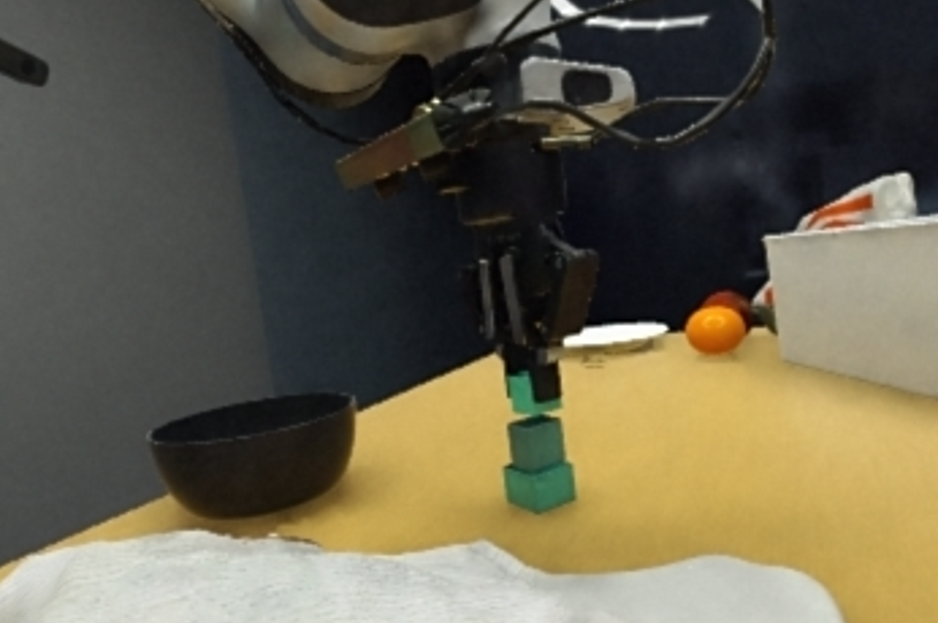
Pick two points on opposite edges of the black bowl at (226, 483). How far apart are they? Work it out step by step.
True span ≈ 15.0 cm
Opposite edges: (160, 477), (354, 438)
Span in the image = √((354 − 160)² + (477 − 438)²) = 198 px
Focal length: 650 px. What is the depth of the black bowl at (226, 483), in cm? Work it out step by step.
Distance from the camera = focal length × true span / span in the image = 650 × 15.0 / 198 = 49.2 cm
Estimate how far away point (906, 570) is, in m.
0.323
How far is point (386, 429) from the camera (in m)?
0.754
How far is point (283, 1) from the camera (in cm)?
39.2
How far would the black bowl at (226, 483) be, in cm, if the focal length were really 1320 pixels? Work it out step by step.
Distance from the camera = focal length × true span / span in the image = 1320 × 15.0 / 198 = 100.0 cm
